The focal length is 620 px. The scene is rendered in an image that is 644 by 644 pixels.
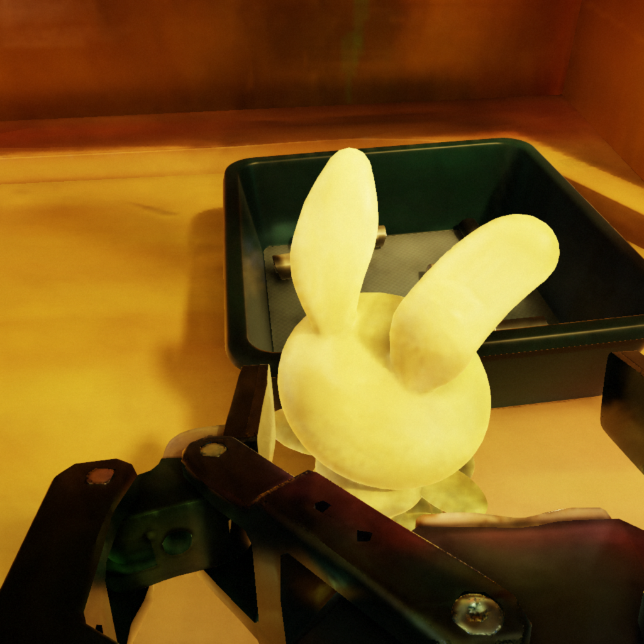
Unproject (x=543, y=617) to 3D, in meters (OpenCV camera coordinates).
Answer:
(0.027, 0.036, 0.076)

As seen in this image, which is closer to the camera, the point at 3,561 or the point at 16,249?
the point at 3,561

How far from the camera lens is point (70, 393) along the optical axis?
0.278 m

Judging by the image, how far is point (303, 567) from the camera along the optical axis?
0.310ft

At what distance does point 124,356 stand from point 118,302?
4.5 centimetres

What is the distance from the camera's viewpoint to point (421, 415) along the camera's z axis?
0.495ft

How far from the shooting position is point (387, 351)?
0.503ft

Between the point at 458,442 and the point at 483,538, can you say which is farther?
the point at 458,442

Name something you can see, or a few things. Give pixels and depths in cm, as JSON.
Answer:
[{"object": "white bunny figurine", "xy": [420, 404], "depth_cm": 15.1}]

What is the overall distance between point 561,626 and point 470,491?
102mm

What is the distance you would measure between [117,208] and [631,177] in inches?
12.93

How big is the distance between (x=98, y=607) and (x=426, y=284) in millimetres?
87

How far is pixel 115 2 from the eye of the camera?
44.4 cm

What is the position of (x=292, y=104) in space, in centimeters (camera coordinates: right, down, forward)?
(-2.4, -17.3, 49.7)

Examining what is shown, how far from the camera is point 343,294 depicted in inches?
6.05

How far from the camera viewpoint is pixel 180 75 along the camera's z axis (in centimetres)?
47.7

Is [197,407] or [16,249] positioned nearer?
[197,407]

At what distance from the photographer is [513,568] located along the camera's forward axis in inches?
3.36
